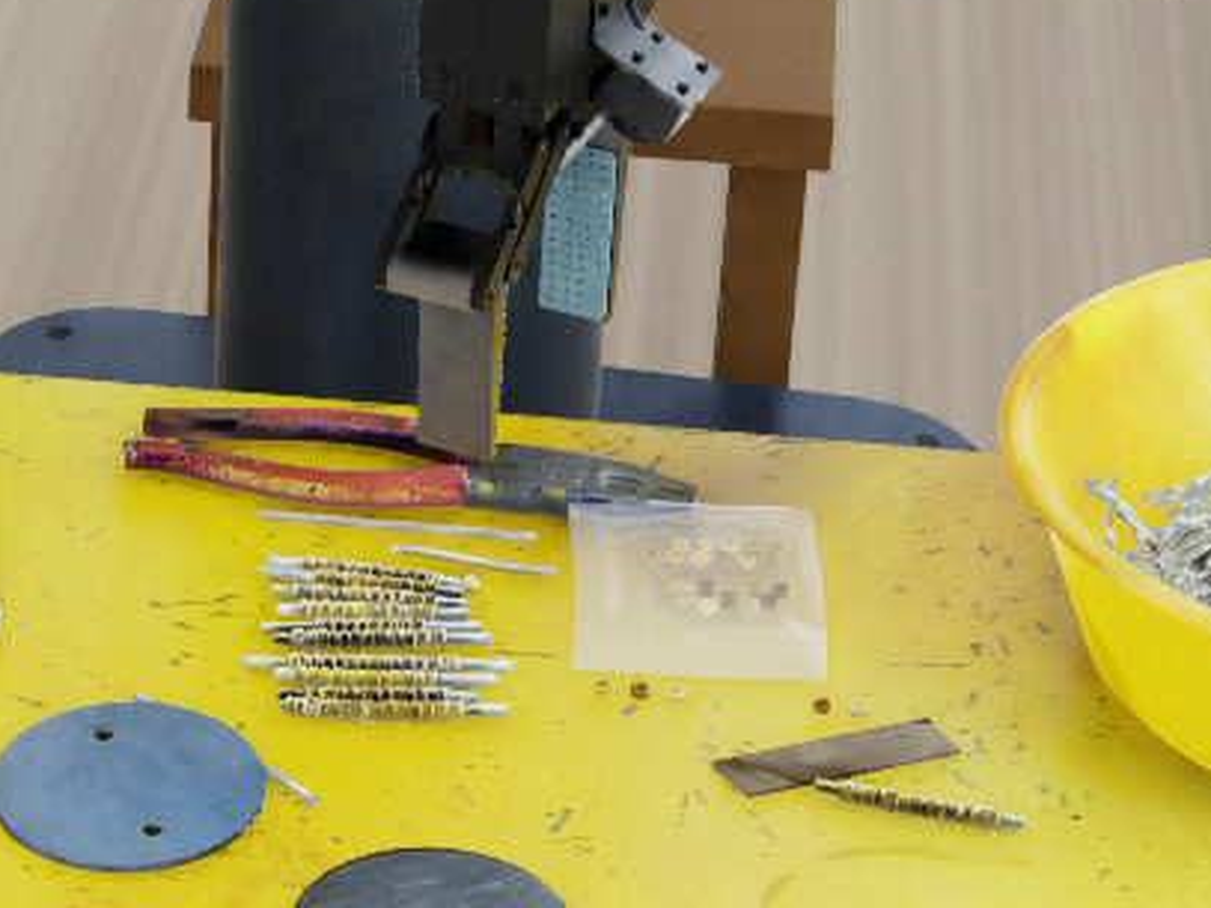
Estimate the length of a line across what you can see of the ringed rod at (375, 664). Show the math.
Physical span ≈ 8.8 cm
Opposite edges: (244, 662), (511, 667)
Span in the image = √((511 - 244)² + (667 - 662)²) = 267 px
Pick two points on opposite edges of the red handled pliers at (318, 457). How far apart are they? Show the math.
Physical span ≈ 18.8 cm
Opposite edges: (122, 449), (657, 471)
Span in the image = √((657 - 122)² + (471 - 449)²) = 535 px
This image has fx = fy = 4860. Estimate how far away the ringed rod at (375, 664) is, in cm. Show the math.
Depth = focal length × physical span / span in the image = 4860 × 8.8 / 267 = 160.2 cm
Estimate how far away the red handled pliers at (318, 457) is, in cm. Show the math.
Depth = focal length × physical span / span in the image = 4860 × 18.8 / 535 = 170.8 cm
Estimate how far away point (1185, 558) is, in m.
1.641
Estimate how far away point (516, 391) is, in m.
1.902
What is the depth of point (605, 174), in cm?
150.0
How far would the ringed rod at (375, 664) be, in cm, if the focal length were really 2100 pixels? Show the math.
Depth = focal length × physical span / span in the image = 2100 × 8.8 / 267 = 69.2 cm
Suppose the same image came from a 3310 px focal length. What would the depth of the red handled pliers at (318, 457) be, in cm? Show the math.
Depth = focal length × physical span / span in the image = 3310 × 18.8 / 535 = 116.3 cm
